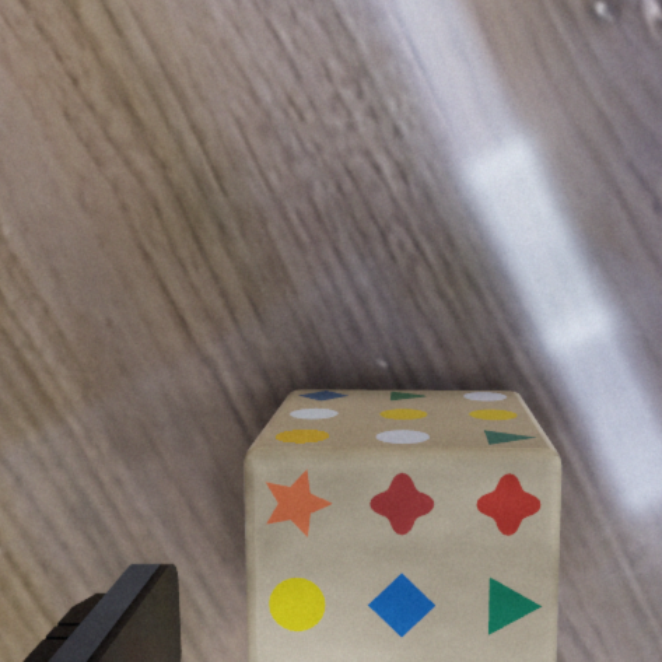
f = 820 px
Does point (300, 303) appear on the right-hand side relative to the gripper?
no
State the distance between the gripper fingertips and point (191, 428). I need it in centimetres. No need to be exact. Leave out the unit.
8
Based on this wrist cam shot, is point (111, 575) left of where the TCP is now?
yes
How far is point (300, 303) from me, looking through this camera? I need it in centimetres. No need to be exact. Leave out the unit.
20
How much distance separates the camera from point (111, 575)? I need it in centimetres. No need to be exact. Leave out the unit.
21
